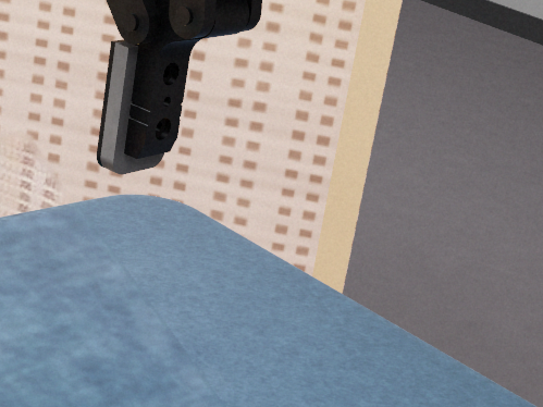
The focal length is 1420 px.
**Work out how far the spot at (127, 59) is from the camera's viewpoint.
Options: 67.9cm | 38.6cm | 22.0cm**
38.6cm

**Report the depth value at the spot at (134, 127).
Options: 65.1cm | 39.4cm**
39.4cm

**Would you say the spot at (143, 56) lies more than 20cm from where the camera is?
Options: No | Yes**
Yes

